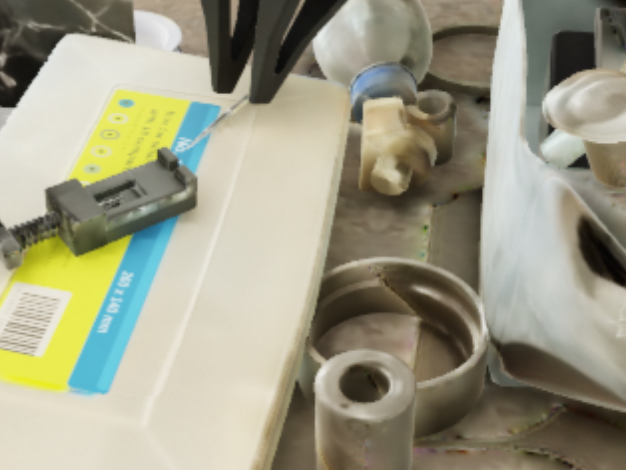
Is the small steel bushing @ (371, 395) further back in the scene than the wide steel ring @ (417, 293)? Write 1 for yes and 0 for no.

0

Is the point at (98, 287) further back in the scene than the beige pipe fitting @ (391, 170)? Write 1 for yes and 0 for no.

0

Is the point at (218, 180) further back in the scene than the point at (521, 226)? Write 1 for yes and 0 for no.

1

Is the point at (609, 144) further back in the scene than the point at (38, 228)? Write 1 for yes and 0 for no.

0

What's the length of the vector from the beige pipe fitting @ (391, 170) to the point at (521, 226)?

around 0.132 m

The point at (66, 335) — depth?

around 0.375 m

how far between the small steel bushing @ (371, 395) and the wide steel ring @ (417, 293)

around 0.084 m

what depth is the point at (623, 235) at

around 0.365 m

